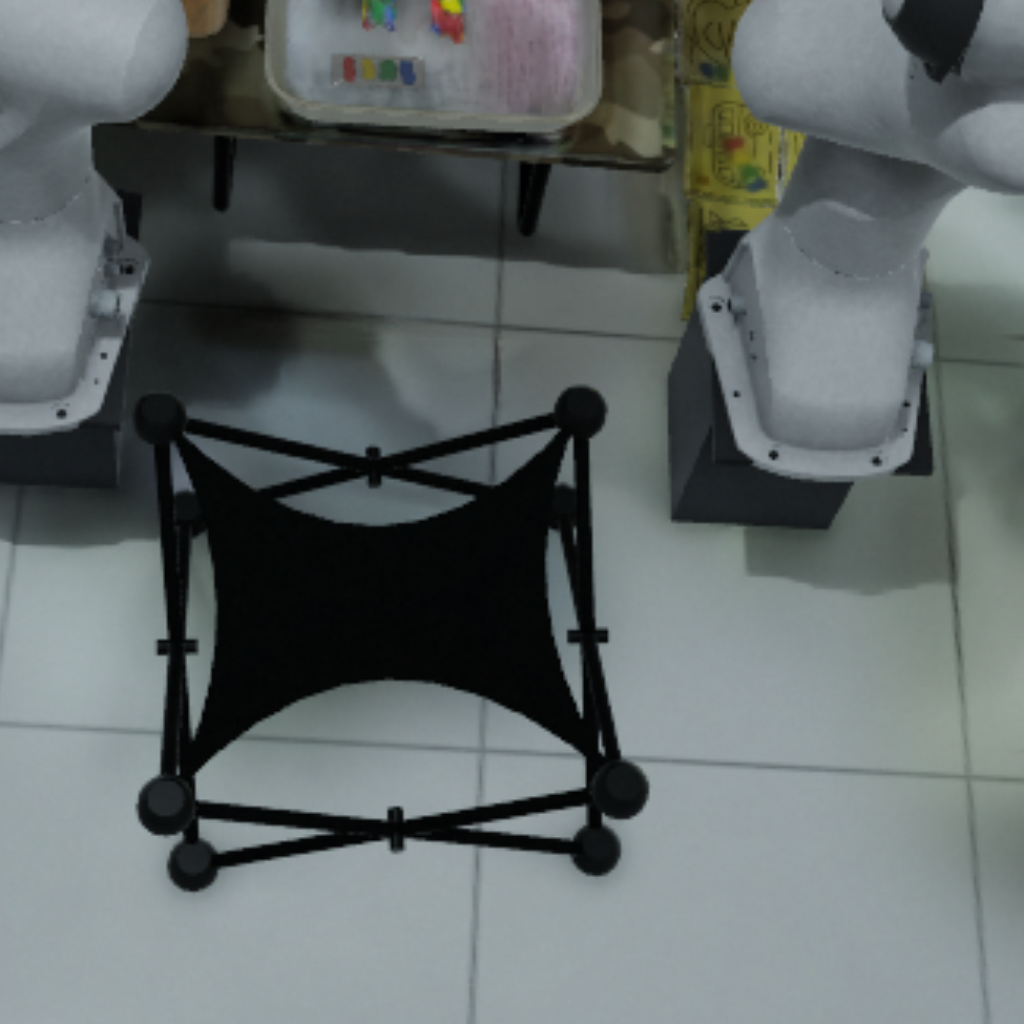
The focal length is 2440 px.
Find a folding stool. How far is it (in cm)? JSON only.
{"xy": [436, 603], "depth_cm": 183.1}
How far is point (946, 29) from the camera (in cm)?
129.7
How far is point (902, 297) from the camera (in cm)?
183.3
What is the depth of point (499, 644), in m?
1.814
